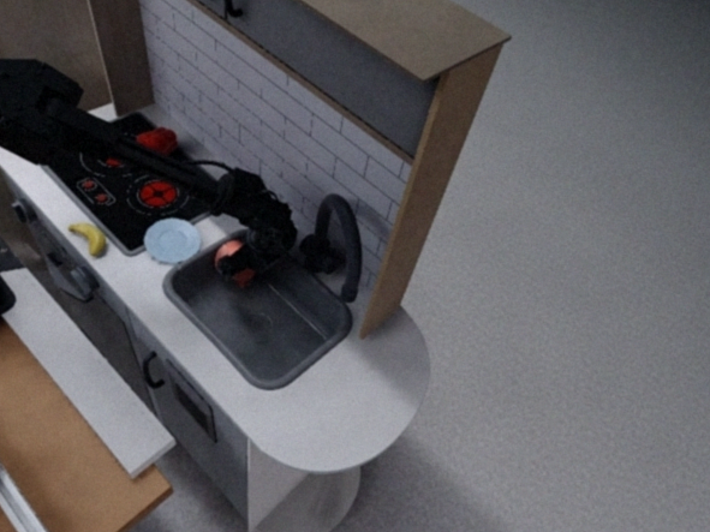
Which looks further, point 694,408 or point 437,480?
point 694,408

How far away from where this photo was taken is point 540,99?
227.4 cm

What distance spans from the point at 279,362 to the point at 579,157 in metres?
1.722

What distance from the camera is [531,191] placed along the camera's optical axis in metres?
1.877

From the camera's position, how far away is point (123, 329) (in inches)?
32.54

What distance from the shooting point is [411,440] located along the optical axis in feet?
4.068

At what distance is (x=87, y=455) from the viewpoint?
637 mm

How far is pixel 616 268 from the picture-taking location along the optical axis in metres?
1.704

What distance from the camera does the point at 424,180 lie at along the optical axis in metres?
0.523

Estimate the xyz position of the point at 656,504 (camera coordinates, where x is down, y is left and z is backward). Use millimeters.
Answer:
(572, -721, -1231)

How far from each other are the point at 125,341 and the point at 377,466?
629mm

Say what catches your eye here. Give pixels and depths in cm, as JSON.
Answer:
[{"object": "light blue plate", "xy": [174, 237], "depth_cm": 79.1}, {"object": "toy oven door", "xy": [100, 333], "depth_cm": 101.4}, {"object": "grey door", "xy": [231, 446], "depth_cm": 72.9}]

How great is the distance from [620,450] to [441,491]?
19.42 inches

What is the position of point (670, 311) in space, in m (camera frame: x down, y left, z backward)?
(0.144, -0.994, -1.623)

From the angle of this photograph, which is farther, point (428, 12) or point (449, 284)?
point (449, 284)

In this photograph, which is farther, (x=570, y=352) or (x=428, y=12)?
(x=570, y=352)

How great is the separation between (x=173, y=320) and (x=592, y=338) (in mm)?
1238

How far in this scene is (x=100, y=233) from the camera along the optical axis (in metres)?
0.758
